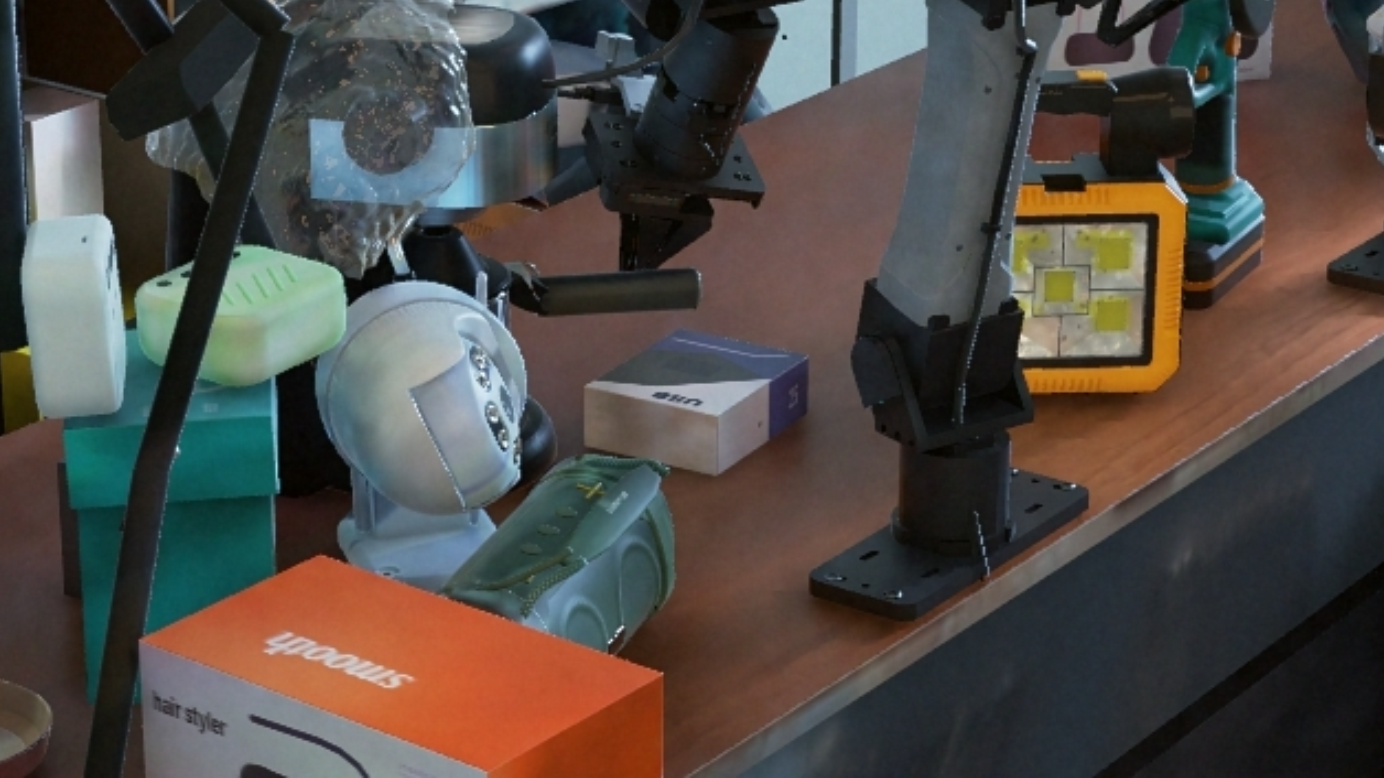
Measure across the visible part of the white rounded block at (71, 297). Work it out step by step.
Actual size ≈ 10.2 cm
Edges: (62, 218), (85, 416)
Size in the image = sqrt((85 - 62)^2 + (416 - 218)^2) = 199 px
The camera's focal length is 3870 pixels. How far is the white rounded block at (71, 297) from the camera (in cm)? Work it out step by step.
Distance = focal length * actual size / size in the image = 3870 * 10.2 / 199 = 198.4 cm
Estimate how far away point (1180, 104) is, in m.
2.346
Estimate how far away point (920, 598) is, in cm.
210.2
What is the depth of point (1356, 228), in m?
2.712
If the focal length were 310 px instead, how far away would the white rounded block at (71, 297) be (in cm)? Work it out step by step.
Distance = focal length * actual size / size in the image = 310 * 10.2 / 199 = 15.9 cm
